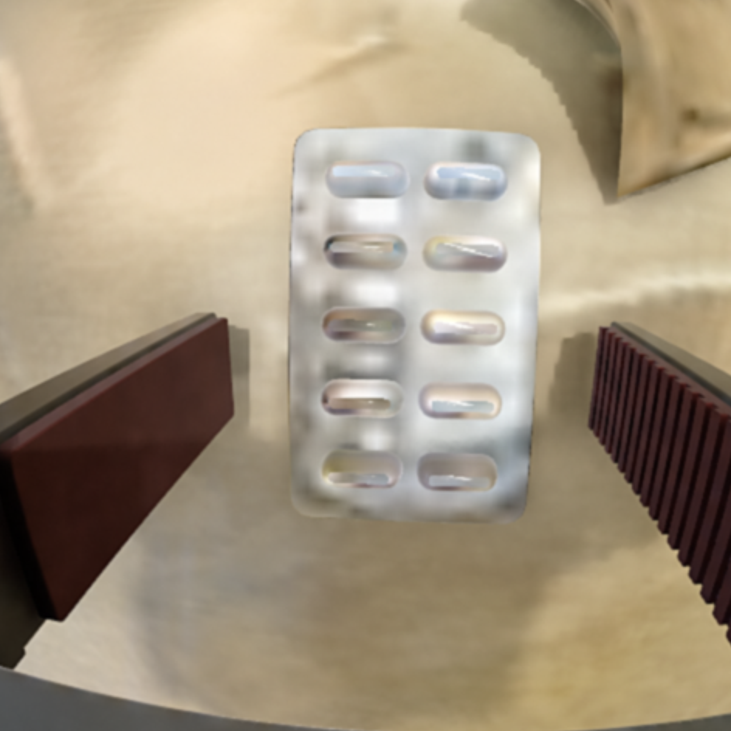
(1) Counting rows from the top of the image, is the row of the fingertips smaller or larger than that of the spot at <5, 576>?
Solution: smaller
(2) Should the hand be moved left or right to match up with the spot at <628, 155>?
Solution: right
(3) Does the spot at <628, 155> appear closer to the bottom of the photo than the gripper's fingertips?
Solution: no
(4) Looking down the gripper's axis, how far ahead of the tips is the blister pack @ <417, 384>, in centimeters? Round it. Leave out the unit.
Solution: 1
